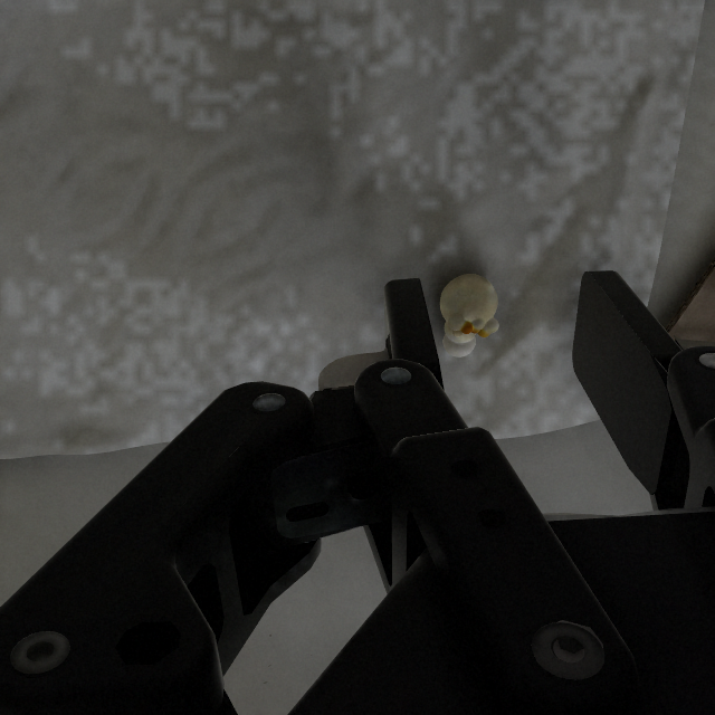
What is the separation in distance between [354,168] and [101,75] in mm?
51

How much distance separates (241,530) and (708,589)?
64mm

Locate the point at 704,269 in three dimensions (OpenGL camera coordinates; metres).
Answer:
(0.076, 0.019, -0.185)

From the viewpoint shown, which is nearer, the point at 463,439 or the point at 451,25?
the point at 463,439

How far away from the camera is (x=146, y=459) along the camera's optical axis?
0.20m

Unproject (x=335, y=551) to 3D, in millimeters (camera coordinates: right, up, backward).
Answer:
(-6, -50, -218)

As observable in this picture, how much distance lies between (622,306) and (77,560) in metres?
0.10

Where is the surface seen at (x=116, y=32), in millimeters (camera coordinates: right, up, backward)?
(-44, 60, -156)

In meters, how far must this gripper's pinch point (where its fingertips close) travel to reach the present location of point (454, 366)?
0.02

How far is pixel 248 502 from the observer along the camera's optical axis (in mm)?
118

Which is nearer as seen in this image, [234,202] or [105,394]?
[234,202]

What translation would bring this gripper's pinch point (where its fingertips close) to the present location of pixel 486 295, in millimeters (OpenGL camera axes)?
(-1, 5, -5)

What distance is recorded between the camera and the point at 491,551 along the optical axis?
0.08 m

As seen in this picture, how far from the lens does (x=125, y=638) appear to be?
0.261 feet

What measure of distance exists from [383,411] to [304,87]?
0.08 meters

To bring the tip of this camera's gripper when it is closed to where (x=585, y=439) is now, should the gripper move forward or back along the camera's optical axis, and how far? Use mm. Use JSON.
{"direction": "forward", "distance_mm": 36}

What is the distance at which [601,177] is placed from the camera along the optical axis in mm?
172

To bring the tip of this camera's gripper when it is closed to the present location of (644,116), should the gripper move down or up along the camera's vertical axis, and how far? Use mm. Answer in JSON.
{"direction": "up", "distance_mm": 39}

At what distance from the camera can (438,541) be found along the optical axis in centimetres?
8.6

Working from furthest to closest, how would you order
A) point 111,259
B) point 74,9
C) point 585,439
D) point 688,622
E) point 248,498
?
point 585,439
point 111,259
point 74,9
point 248,498
point 688,622

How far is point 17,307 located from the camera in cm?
17.7

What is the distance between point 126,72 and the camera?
0.520 feet

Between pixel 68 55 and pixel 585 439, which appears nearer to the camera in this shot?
pixel 68 55

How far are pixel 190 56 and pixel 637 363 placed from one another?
0.322ft

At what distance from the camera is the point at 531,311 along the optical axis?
7.24 inches

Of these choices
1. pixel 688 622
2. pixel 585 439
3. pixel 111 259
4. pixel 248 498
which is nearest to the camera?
pixel 688 622
